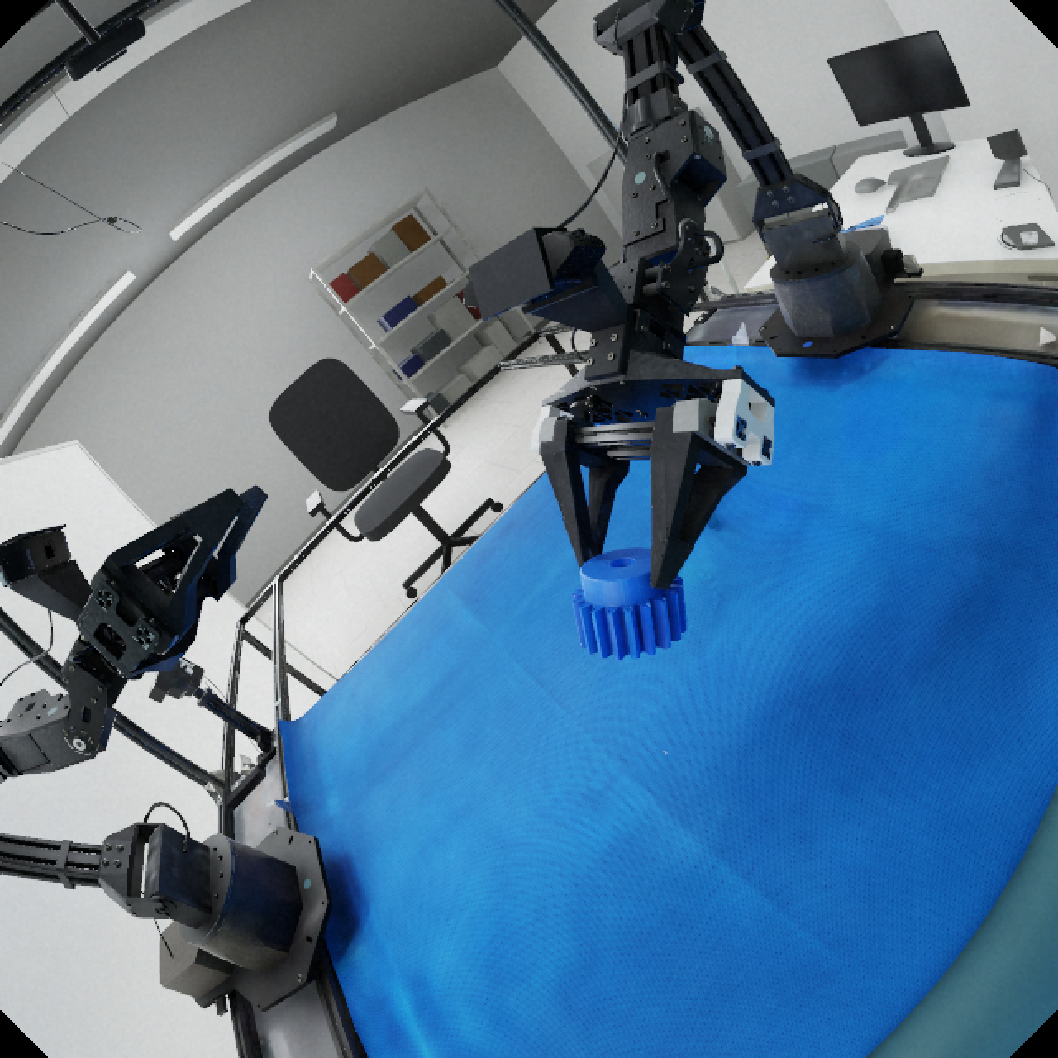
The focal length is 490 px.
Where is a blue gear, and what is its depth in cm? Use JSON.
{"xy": [609, 584], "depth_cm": 25.6}
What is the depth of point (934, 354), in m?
0.374
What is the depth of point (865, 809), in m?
0.205
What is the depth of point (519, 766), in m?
0.383
